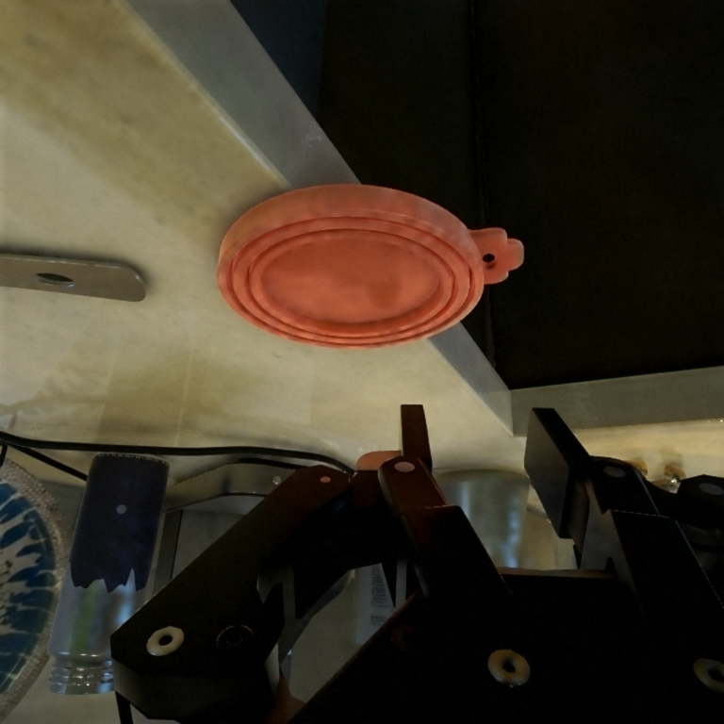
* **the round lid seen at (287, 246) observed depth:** 16.2 cm
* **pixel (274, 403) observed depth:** 34.3 cm
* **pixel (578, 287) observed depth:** 43.9 cm
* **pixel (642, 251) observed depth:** 42.6 cm
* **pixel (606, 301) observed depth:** 42.4 cm
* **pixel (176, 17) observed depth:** 11.9 cm
